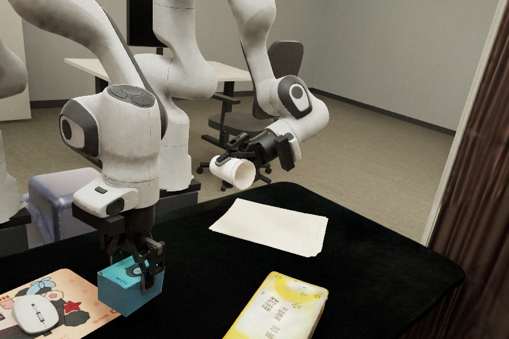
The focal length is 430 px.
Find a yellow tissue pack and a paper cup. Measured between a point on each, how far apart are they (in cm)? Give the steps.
Yellow tissue pack: pixel (280, 328), depth: about 75.5 cm
Paper cup: pixel (238, 177), depth: about 110.4 cm
Gap in the image plane: about 30.7 cm
Depth gap = 110.4 - 75.5 = 34.9 cm
Straight-line distance = sqrt(gap in the image plane^2 + depth gap^2) = sqrt(30.7^2 + 34.9^2) = 46.5 cm
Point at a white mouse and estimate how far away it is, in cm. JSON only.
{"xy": [24, 310], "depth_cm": 77.4}
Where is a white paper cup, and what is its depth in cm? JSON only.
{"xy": [226, 175], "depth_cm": 105.1}
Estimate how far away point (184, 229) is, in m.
1.18
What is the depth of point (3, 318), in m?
0.79
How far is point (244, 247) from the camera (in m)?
1.14
